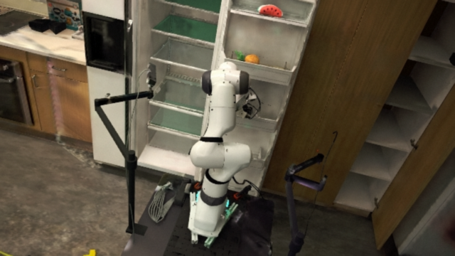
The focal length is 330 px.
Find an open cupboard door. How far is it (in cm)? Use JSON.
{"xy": [392, 200], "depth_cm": 240.3}
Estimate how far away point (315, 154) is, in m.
2.473
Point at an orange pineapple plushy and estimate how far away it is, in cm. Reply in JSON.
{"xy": [249, 57], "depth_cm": 187.5}
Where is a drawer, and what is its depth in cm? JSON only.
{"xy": [52, 66], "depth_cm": 246.2}
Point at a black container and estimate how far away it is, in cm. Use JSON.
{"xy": [45, 25], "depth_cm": 263.7}
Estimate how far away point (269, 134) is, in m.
2.284
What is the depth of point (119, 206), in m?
2.493
